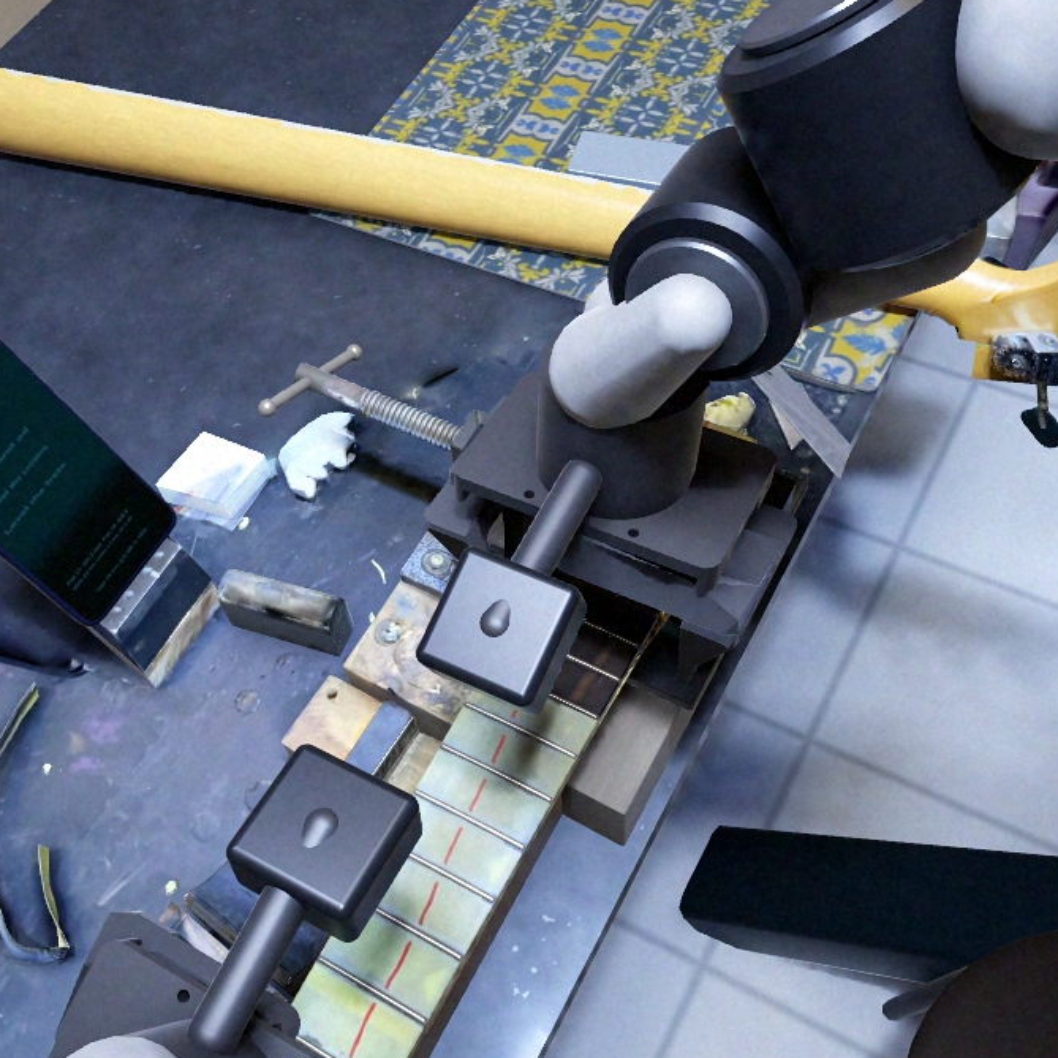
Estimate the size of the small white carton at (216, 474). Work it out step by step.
True size ≈ 4.6 cm
Edges: (188, 507), (242, 446)
Apparent size = sqrt((242 - 188)^2 + (507 - 446)^2) = 81 px
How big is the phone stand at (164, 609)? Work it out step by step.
True size ≈ 6.1 cm
Edges: (121, 657), (202, 568)
Apparent size = sqrt((202 - 121)^2 + (657 - 568)^2) = 120 px
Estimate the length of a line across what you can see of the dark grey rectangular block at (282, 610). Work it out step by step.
True size ≈ 7.2 cm
Edges: (216, 591), (352, 630)
Apparent size = sqrt((352 - 216)^2 + (630 - 591)^2) = 141 px
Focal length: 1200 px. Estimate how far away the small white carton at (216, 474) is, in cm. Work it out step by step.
Distance = focal length * true size / apparent size = 1200 * 4.6 / 81 = 68.1 cm
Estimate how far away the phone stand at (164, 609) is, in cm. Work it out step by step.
Distance = focal length * true size / apparent size = 1200 * 6.1 / 120 = 61.0 cm
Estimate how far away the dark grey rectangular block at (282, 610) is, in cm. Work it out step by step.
Distance = focal length * true size / apparent size = 1200 * 7.2 / 141 = 61.3 cm
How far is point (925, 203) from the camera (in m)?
0.281
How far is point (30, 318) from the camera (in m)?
0.776
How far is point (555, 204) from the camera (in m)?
0.705
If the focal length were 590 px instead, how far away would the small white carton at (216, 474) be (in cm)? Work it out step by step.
Distance = focal length * true size / apparent size = 590 * 4.6 / 81 = 33.5 cm
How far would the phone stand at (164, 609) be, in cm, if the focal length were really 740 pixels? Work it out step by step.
Distance = focal length * true size / apparent size = 740 * 6.1 / 120 = 37.6 cm
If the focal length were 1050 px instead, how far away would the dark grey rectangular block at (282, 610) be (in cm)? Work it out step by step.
Distance = focal length * true size / apparent size = 1050 * 7.2 / 141 = 53.6 cm
